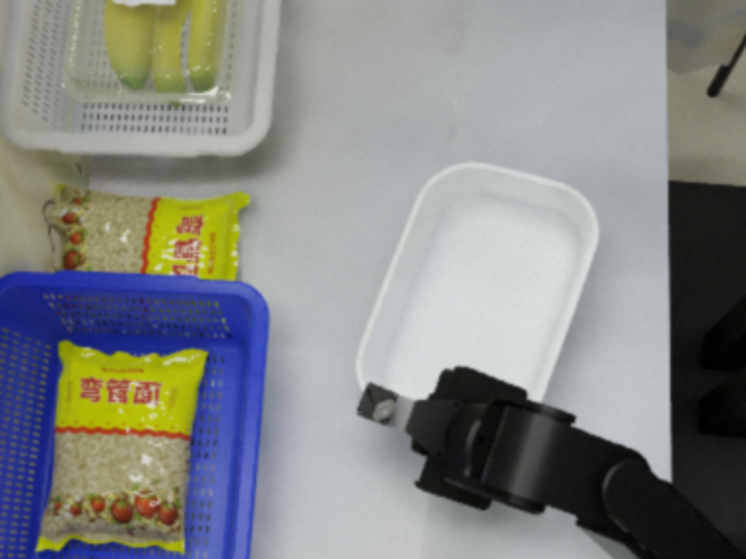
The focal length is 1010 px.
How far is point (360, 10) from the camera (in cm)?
106.6
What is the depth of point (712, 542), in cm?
72.5
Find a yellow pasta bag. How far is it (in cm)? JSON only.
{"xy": [131, 480], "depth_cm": 94.8}
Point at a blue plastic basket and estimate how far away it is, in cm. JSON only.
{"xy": [251, 327], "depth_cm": 90.3}
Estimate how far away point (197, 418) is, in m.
0.995
